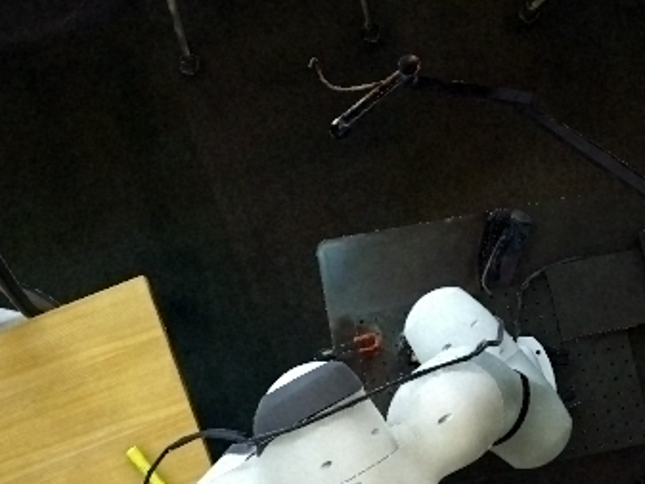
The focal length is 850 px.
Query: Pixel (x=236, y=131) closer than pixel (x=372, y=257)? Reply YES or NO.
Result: NO
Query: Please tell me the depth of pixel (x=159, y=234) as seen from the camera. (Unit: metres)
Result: 2.32m
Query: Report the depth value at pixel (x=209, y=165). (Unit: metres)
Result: 2.35m
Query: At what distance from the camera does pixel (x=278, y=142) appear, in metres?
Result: 2.36m
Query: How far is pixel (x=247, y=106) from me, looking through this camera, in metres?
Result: 2.39m
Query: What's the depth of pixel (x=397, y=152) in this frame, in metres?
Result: 2.33m
